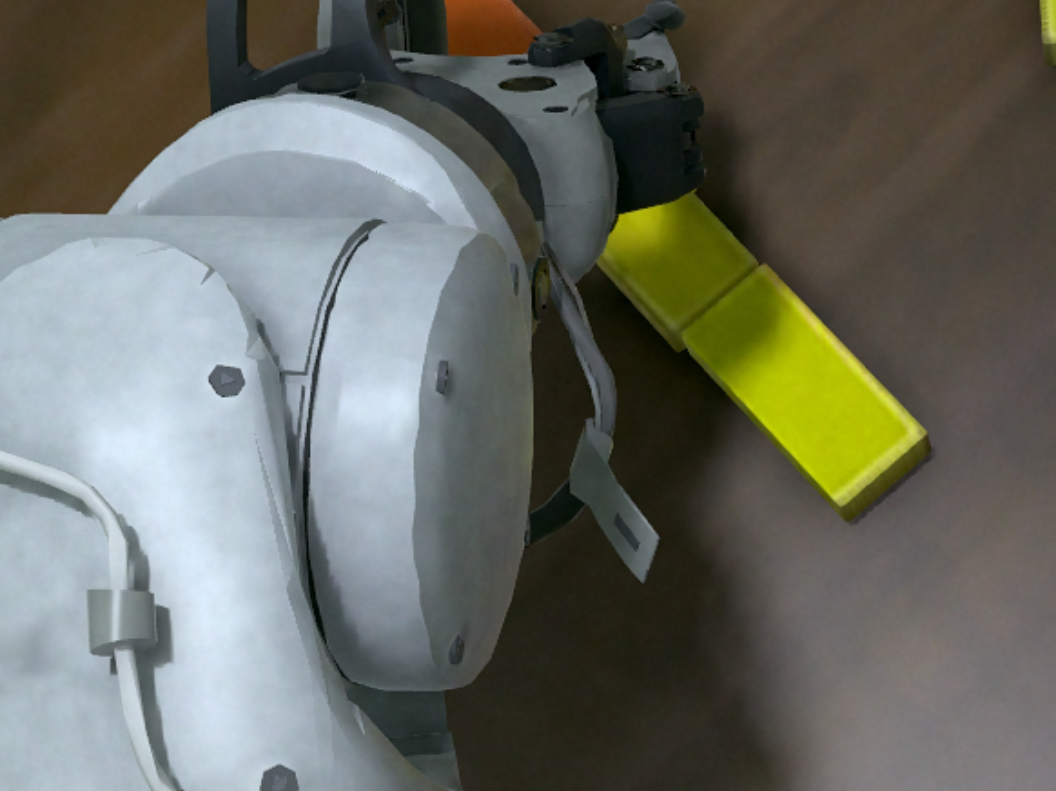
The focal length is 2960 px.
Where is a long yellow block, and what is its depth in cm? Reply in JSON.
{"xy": [773, 334], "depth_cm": 73.3}
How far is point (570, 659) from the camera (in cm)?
73.1
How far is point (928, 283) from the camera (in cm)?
74.4
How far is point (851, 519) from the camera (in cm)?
72.6
